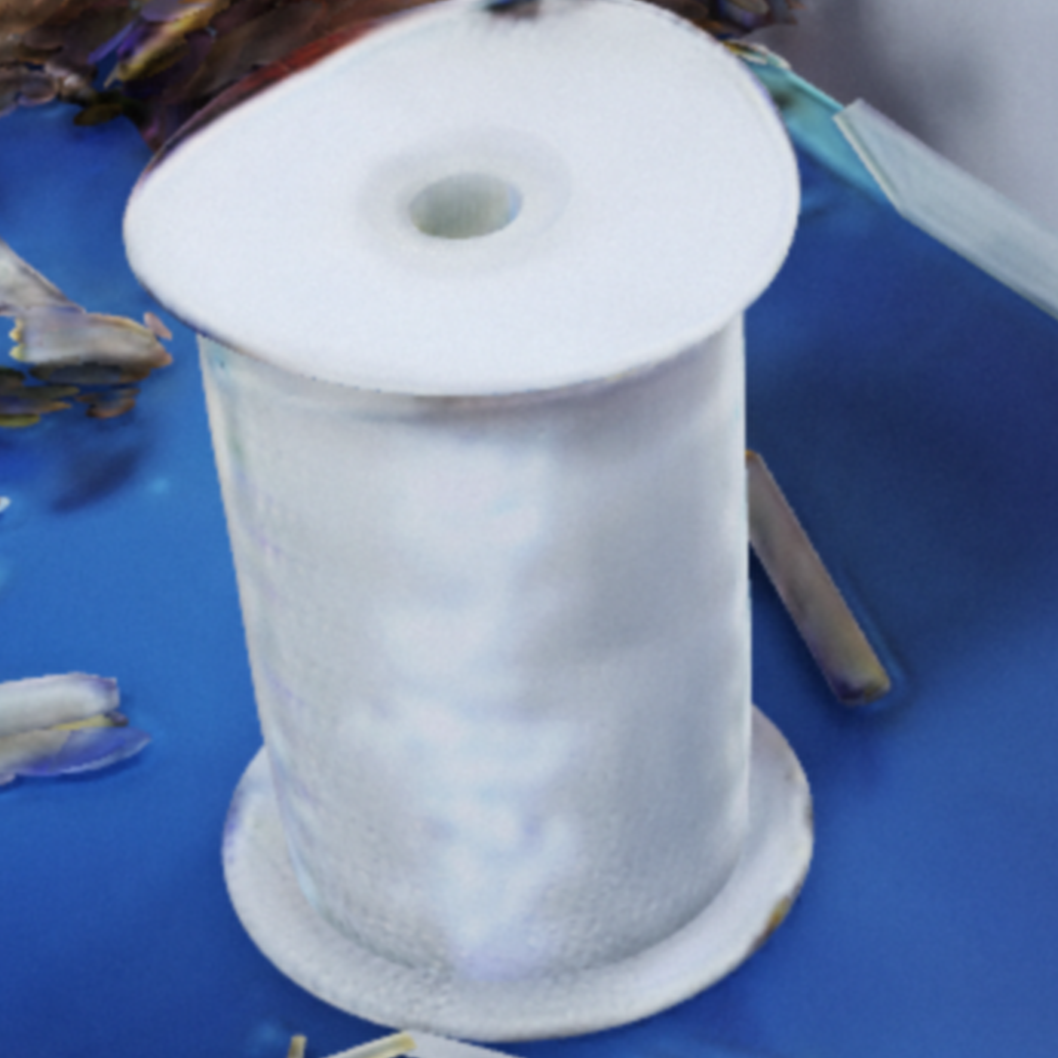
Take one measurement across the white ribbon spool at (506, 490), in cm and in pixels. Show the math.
Physical size ≈ 15.6 cm
Opposite edges: (429, 3), (592, 1033)
Apparent size = √((592 − 429)² + (1033 − 3)²) = 1043 px
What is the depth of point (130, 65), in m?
0.70
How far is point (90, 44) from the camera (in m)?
0.76
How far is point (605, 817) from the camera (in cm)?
51.9
